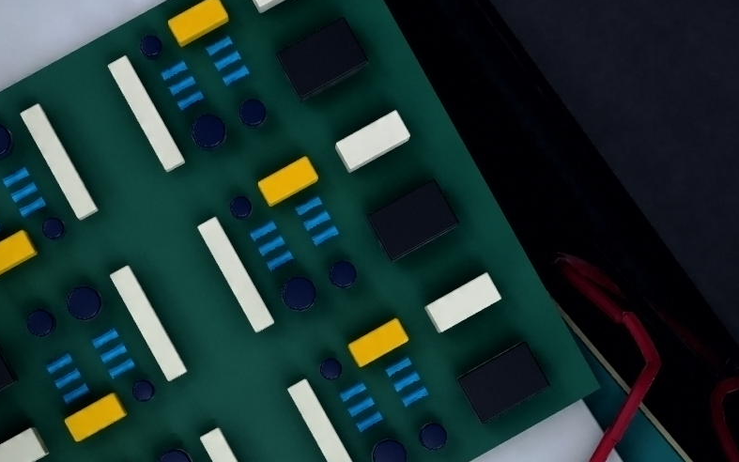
What's the depth to the spot at pixel (x=604, y=128)?
about 100.5 centimetres
Tell me the distance from the camera to the spot at pixel (x=69, y=324).
about 67.0 centimetres
What's the camera's distance to the spot at pixel (x=682, y=201)?
about 100.4 centimetres
camera to the spot at pixel (x=730, y=322) distance pls
about 100.2 centimetres
Estimate the distance from the camera to the spot at pixel (x=358, y=320).
about 67.2 centimetres
